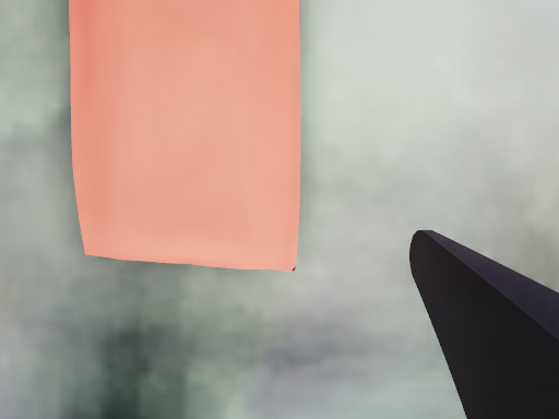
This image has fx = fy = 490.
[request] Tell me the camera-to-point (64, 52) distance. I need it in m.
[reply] 0.098 m.
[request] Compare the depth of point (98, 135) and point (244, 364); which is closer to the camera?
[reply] Point (98, 135).
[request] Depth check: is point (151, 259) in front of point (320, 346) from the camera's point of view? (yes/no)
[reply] Yes.
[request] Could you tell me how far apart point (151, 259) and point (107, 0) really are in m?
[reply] 0.077 m.
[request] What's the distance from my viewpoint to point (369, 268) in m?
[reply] 0.158 m.
